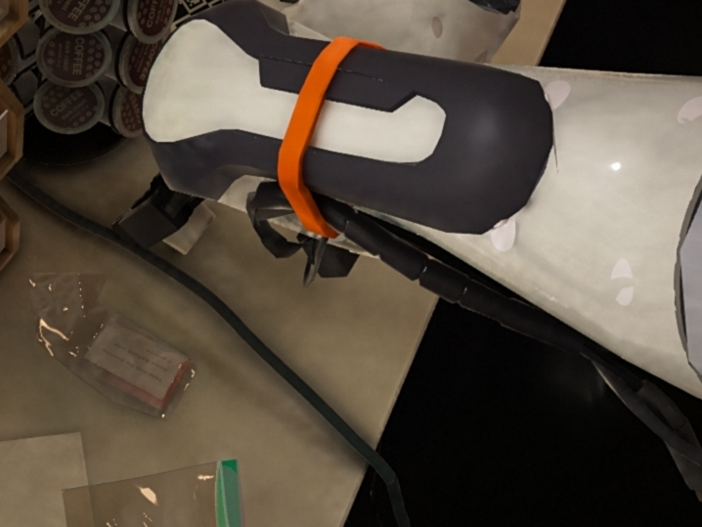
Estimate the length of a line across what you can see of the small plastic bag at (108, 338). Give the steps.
Physical span ~ 13.7 cm
Edges: (32, 272), (179, 400)
Span in the image = sqrt((179 - 32)**2 + (400 - 272)**2) = 195 px
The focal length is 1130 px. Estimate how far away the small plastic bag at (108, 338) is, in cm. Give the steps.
Depth = focal length * physical span / span in the image = 1130 * 13.7 / 195 = 79.4 cm
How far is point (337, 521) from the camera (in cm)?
77.7
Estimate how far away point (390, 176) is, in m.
0.406
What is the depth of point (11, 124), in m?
0.682
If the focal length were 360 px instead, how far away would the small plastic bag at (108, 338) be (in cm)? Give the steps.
Depth = focal length * physical span / span in the image = 360 * 13.7 / 195 = 25.3 cm
